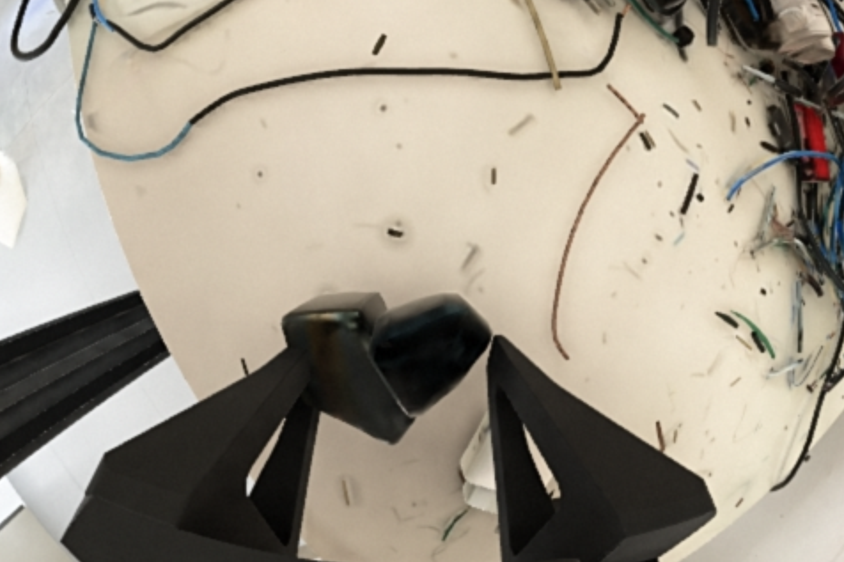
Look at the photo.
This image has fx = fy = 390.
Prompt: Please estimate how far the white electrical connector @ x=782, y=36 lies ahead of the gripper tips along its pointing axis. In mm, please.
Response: 84mm along the approach axis.

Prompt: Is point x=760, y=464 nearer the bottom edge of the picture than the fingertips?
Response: Yes.

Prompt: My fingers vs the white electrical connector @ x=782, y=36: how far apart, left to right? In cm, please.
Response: 20.7cm to the right, more or less.

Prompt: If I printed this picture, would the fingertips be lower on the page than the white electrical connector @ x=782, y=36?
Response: Yes.

